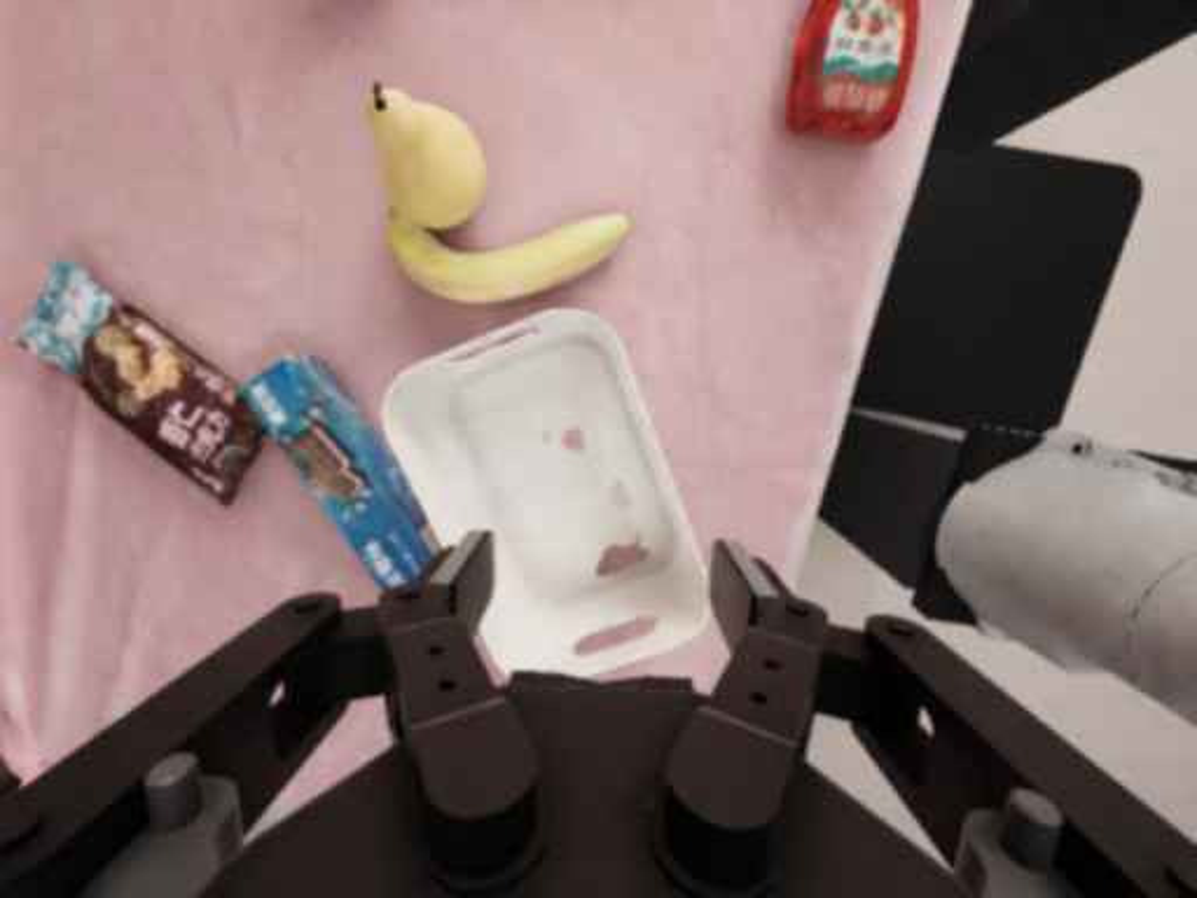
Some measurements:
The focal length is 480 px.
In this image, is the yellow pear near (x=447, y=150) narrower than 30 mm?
No.
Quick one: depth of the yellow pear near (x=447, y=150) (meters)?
The camera is 0.314 m from the yellow pear near (x=447, y=150).
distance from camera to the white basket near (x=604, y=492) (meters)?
0.426 m from the camera.
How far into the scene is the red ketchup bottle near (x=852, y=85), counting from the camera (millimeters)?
324 mm.
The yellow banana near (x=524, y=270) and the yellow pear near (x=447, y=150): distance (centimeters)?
They're about 8.7 cm apart.
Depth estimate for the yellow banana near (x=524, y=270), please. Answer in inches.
That's 14.1 in.
